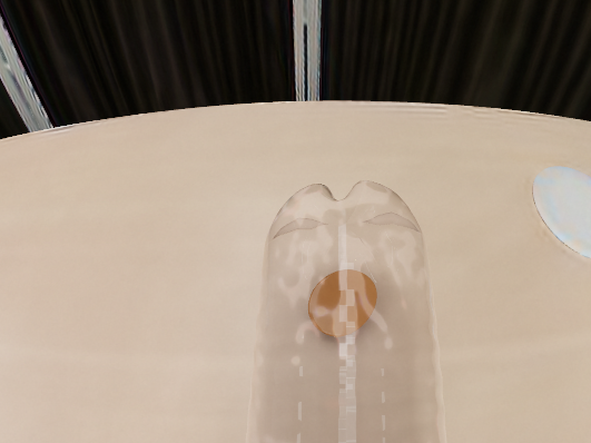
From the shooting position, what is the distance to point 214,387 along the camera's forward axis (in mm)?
153

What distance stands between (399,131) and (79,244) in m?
0.206

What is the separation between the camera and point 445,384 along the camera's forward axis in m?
0.150

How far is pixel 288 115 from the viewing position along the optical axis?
260 mm

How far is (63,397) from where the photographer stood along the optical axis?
0.489 ft

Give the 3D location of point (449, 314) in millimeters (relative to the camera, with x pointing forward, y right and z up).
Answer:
(170, 71, -42)

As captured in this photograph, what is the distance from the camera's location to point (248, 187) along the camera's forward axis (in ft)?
0.723

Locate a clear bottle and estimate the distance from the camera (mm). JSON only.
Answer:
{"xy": [330, 353], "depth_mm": 99}

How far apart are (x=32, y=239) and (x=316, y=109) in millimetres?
202

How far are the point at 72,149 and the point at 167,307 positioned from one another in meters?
0.156

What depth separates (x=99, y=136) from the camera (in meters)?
0.259

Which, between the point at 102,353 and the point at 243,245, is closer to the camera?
the point at 102,353

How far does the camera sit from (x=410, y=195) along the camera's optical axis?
0.701ft

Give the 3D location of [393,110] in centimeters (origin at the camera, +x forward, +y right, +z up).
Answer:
(26.1, 6.7, 7.7)

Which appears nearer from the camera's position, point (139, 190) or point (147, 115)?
point (139, 190)

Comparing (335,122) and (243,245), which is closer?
(243,245)

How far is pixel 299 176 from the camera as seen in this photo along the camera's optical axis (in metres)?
0.224

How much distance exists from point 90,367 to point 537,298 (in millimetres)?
220
